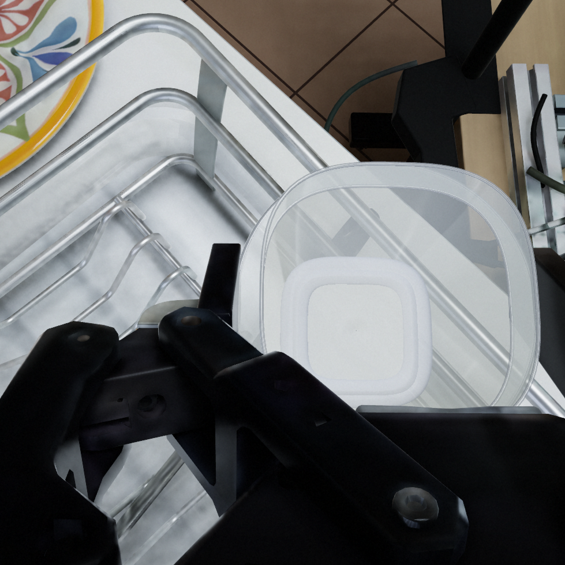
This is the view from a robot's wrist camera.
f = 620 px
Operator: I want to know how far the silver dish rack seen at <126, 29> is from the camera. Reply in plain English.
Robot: 27.6 centimeters.
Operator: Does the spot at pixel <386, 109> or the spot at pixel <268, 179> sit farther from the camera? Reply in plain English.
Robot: It would be the spot at pixel <386, 109>.
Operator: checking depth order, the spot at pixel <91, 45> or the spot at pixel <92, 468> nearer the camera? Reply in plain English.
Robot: Going with the spot at pixel <92, 468>.
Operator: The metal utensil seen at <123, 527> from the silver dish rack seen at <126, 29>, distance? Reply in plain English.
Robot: Just about 23.4 centimeters.
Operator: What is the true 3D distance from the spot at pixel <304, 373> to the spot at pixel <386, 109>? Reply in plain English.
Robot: 141.6 centimeters or so.
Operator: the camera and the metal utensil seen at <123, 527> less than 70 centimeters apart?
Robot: Yes
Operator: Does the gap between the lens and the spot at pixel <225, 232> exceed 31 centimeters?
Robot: Yes
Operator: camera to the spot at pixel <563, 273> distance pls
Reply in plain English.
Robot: Somewhere near 14.3 centimeters.
